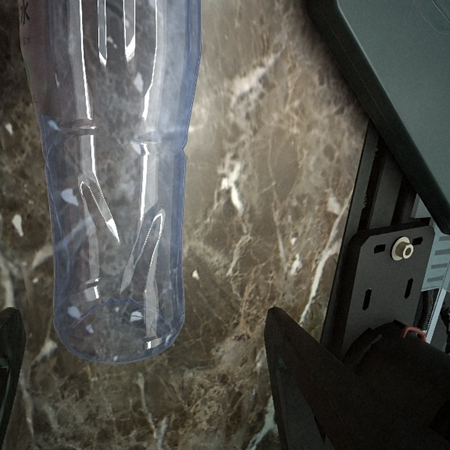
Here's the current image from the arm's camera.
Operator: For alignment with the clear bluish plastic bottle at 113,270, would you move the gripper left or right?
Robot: Left.
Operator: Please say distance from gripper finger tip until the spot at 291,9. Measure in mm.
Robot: ~155 millimeters.
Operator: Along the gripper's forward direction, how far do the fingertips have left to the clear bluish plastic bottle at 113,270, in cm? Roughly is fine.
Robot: ~1 centimeter.
